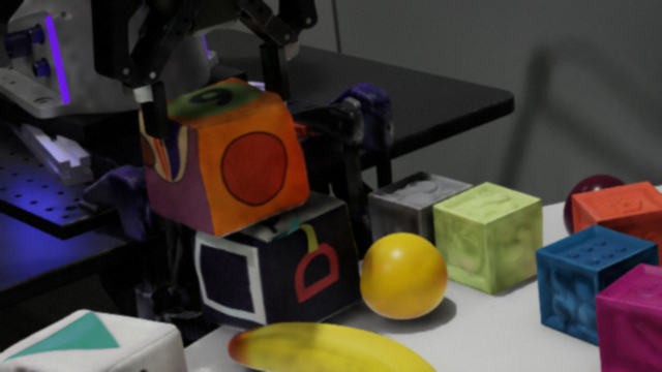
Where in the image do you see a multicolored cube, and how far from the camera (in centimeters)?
(217, 175), 98.1 centimeters

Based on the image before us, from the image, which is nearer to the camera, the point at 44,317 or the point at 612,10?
the point at 612,10

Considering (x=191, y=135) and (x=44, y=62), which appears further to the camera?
(x=44, y=62)

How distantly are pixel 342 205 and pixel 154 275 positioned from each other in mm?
203

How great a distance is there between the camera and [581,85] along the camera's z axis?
7.549ft

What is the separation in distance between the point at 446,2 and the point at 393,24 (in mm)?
143

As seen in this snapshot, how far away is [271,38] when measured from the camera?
1.019 meters

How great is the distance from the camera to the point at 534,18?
7.658 ft

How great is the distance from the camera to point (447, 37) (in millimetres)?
2499

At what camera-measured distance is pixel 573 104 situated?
7.634 ft

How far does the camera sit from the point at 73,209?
1.226 meters

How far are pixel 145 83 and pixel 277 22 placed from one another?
3.91 inches

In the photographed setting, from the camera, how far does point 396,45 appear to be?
8.541 ft

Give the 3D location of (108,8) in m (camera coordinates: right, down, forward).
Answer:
(-0.133, -0.106, 0.938)

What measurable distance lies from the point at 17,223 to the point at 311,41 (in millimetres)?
1584

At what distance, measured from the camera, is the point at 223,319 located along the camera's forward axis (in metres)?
1.053

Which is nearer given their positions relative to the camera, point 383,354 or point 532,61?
point 383,354

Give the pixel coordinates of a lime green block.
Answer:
[499, 240]

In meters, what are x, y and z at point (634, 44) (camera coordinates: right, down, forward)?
(0.425, -0.198, 2.197)
